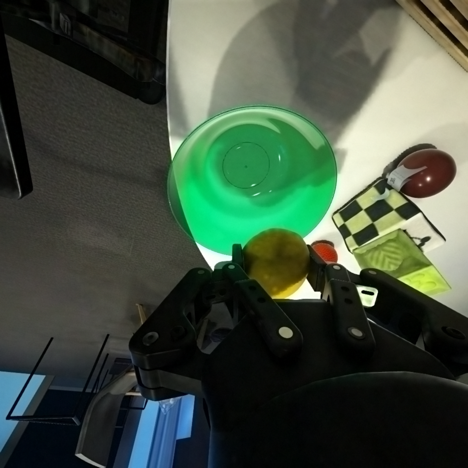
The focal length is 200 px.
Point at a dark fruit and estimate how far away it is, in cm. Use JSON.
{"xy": [444, 163], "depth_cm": 20.2}
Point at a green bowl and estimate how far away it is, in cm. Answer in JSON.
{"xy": [252, 163], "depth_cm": 23.9}
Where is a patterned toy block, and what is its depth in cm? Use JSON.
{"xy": [380, 216], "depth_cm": 22.9}
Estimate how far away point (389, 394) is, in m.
0.033
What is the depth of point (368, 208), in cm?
24.7
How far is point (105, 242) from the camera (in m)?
1.346
